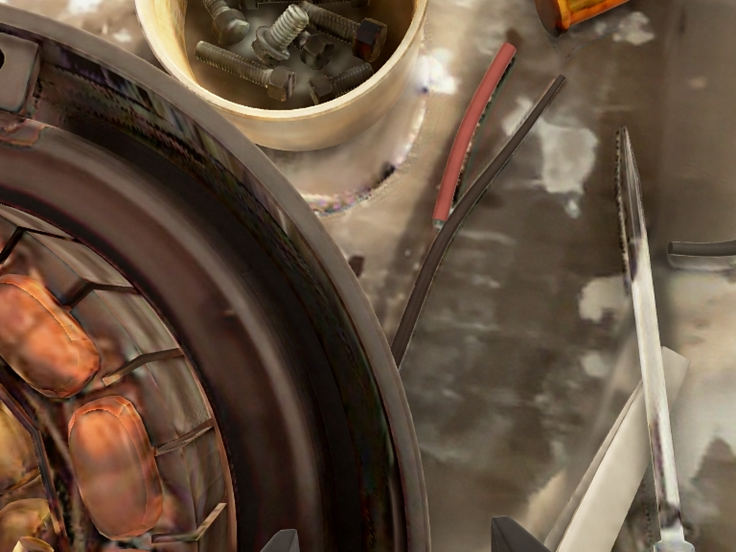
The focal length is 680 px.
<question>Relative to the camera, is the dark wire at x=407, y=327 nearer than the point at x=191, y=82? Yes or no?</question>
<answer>no</answer>
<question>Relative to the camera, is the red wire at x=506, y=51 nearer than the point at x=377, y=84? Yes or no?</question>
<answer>no</answer>
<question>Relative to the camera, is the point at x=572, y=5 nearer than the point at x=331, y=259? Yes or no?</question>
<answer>no</answer>
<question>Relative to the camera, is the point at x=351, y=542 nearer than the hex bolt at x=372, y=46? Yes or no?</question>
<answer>yes</answer>
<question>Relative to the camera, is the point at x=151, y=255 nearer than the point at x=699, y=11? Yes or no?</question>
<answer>yes</answer>
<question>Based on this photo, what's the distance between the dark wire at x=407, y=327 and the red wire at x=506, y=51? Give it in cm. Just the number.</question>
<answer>6.9</answer>
